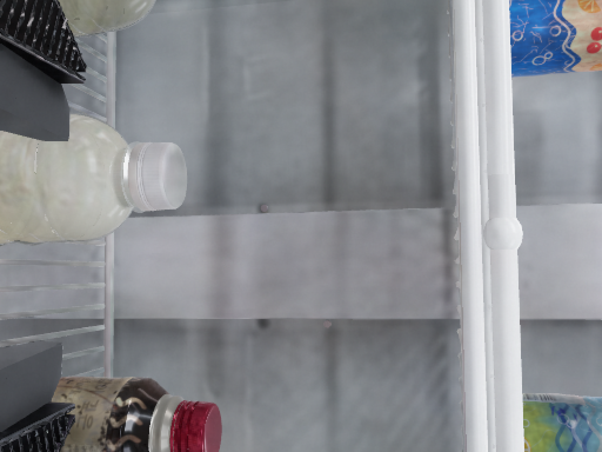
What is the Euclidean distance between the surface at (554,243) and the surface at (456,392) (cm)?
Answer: Between the surface at (554,243) and the surface at (456,392), the distance is 13.5 centimeters.
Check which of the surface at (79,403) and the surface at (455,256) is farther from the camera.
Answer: Between the surface at (79,403) and the surface at (455,256), the greater distance from the camera belongs to the surface at (455,256).
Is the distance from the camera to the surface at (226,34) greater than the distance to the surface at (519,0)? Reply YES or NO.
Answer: YES
